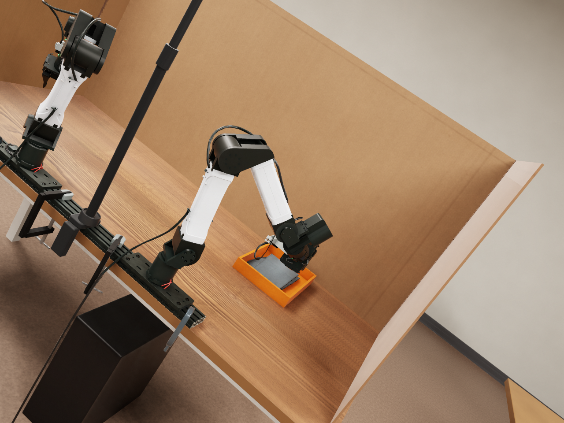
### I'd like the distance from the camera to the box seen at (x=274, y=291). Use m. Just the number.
1.63

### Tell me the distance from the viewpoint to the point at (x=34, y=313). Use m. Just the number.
2.09

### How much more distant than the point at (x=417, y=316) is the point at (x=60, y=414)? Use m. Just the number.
0.48

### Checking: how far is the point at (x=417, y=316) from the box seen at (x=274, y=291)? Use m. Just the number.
0.58

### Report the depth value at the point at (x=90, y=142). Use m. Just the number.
1.88

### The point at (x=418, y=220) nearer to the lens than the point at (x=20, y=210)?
yes

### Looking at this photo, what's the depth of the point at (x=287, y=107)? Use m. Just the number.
1.95

